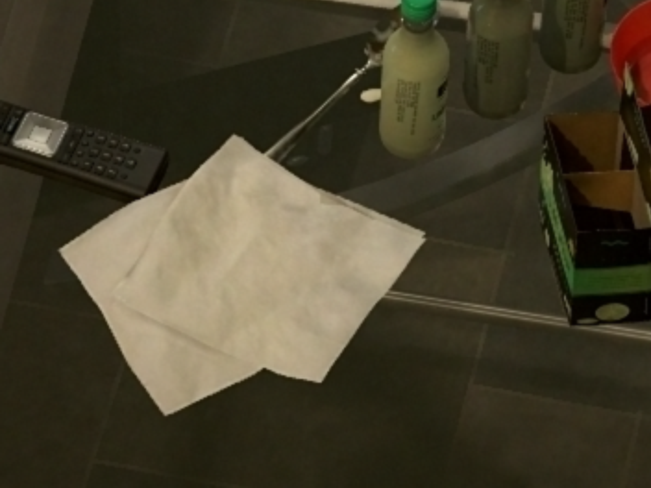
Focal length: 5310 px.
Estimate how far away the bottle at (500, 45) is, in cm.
398.2
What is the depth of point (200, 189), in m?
3.870
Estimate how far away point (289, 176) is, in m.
3.913
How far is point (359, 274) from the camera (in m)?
3.864
